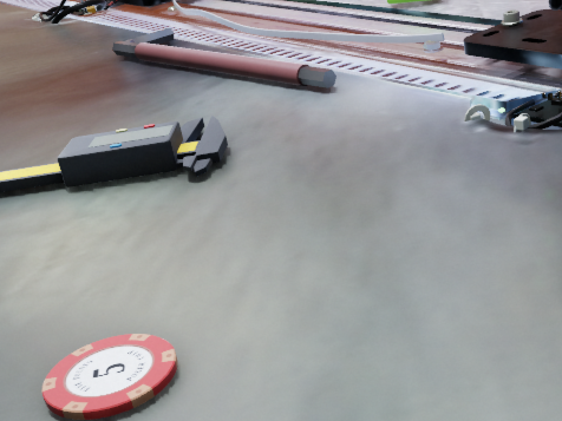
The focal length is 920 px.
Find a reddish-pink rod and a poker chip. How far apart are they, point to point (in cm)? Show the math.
Reddish-pink rod: at (141, 48), depth ≈ 63.8 cm
Poker chip: at (138, 360), depth ≈ 27.6 cm
Offset across the image ≈ 18.0 cm
Depth offset = 63.8 − 27.6 = 36.2 cm
Distance = √(offset across the image² + depth offset²) = √(18.0² + 36.2²) = 40.4 cm
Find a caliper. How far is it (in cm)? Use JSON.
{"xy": [149, 140], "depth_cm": 42.5}
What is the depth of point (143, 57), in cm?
63.8
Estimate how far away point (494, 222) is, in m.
0.328
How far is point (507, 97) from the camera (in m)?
0.473
